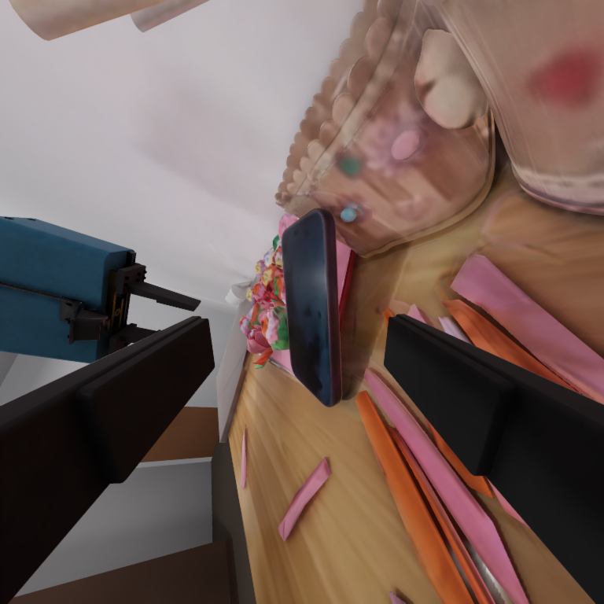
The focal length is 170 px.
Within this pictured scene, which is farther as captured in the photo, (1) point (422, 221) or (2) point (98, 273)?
(2) point (98, 273)

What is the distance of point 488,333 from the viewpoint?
3.12 inches

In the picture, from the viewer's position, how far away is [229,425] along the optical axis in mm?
384

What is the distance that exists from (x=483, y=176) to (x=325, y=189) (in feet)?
0.278

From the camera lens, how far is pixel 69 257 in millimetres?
166

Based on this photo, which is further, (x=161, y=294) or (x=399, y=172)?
(x=161, y=294)

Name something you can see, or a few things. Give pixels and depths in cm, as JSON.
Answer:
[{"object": "dark phone", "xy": [300, 271], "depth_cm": 14.9}, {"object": "red-orange strip", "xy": [463, 561], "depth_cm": 6.8}, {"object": "pink strip", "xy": [440, 473], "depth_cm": 8.0}]

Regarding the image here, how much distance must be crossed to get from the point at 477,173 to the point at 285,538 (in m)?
0.294

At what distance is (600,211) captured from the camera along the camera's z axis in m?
0.064

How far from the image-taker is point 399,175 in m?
0.090

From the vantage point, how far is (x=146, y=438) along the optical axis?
4.1 cm

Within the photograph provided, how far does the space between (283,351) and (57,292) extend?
242mm

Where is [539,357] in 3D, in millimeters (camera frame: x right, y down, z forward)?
(90, 21, 66)

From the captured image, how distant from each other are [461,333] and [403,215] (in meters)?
0.077

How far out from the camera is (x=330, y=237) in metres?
0.115

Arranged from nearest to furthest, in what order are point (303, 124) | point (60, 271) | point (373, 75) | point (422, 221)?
point (373, 75) < point (422, 221) < point (303, 124) < point (60, 271)

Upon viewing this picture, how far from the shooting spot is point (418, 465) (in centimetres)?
8.9

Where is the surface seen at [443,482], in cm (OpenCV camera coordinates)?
(6.3, 8.0, 7.8)
